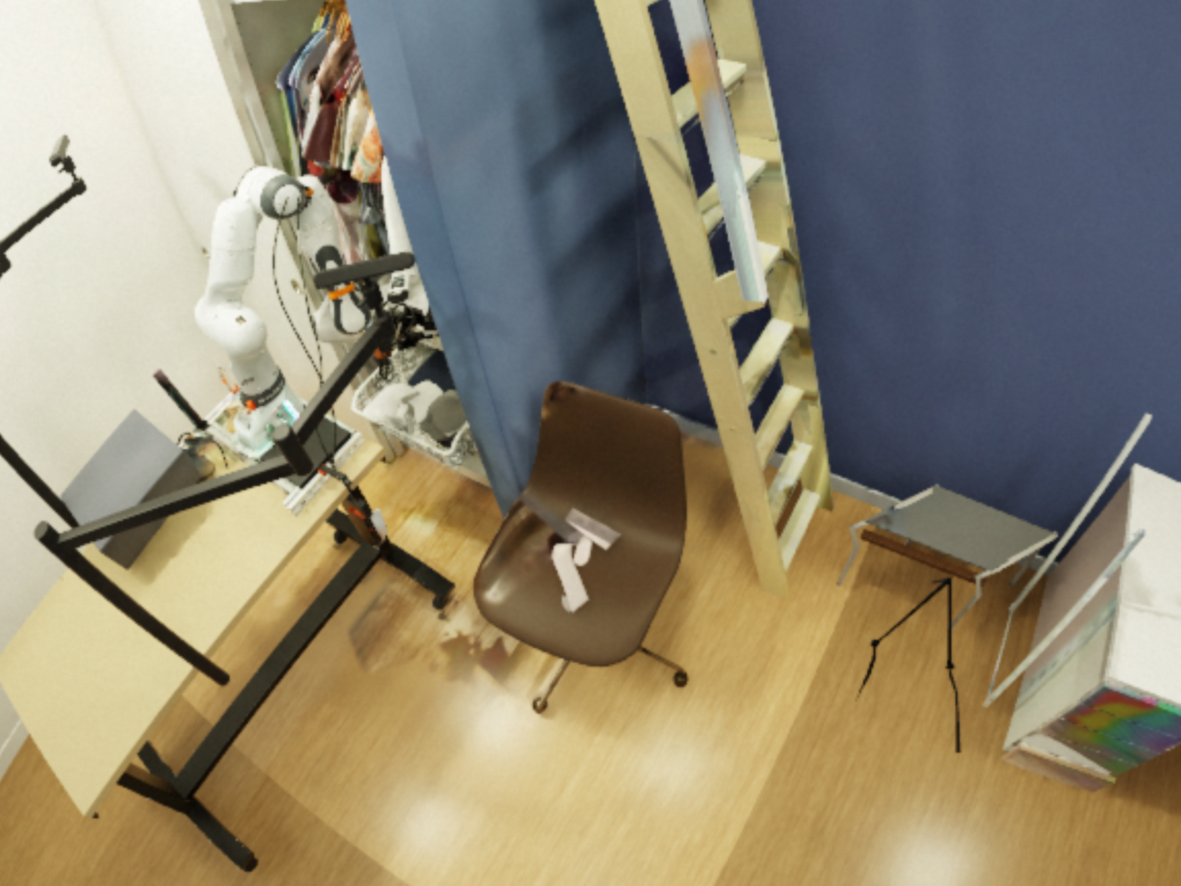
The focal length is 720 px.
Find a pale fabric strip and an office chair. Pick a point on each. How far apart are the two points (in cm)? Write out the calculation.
Pale fabric strip: at (601, 532), depth: about 202.1 cm
Office chair: at (579, 460), depth: about 199.7 cm
Difference in the image plane: about 21.3 cm
Depth difference = 202.1 - 199.7 = 2.4 cm
Straight-line distance = sqrt(difference in the image plane^2 + depth difference^2) = sqrt(21.3^2 + 2.4^2) = 21.4 cm
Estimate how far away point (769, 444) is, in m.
2.07
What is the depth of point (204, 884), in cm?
169.4
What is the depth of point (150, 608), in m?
1.41
